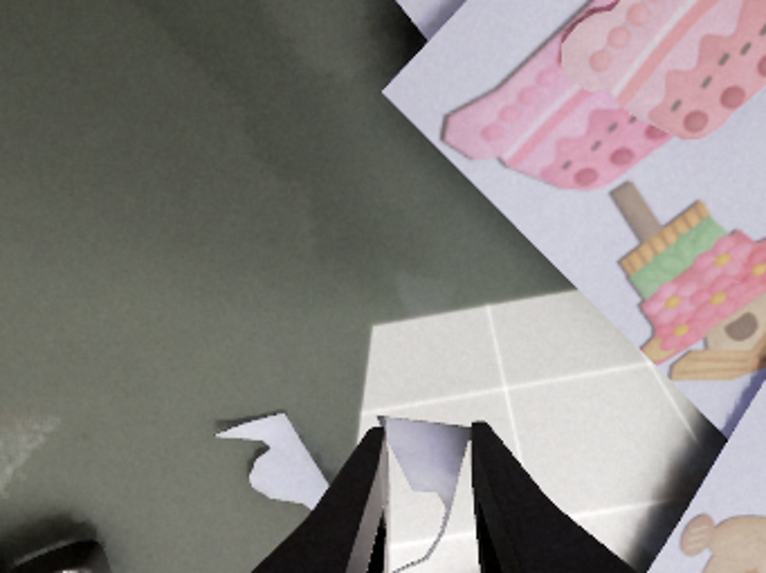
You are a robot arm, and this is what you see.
Query: what correction lines the end effector up with the white paper scrap at (308,486)? horizontal and vertical
Result: Left 3.2 centimetres, down 3.7 centimetres
Query: What is the projected distance from the fingertips to the white paper scrap at (308,486) along the approach direction?
Result: 2.7 centimetres
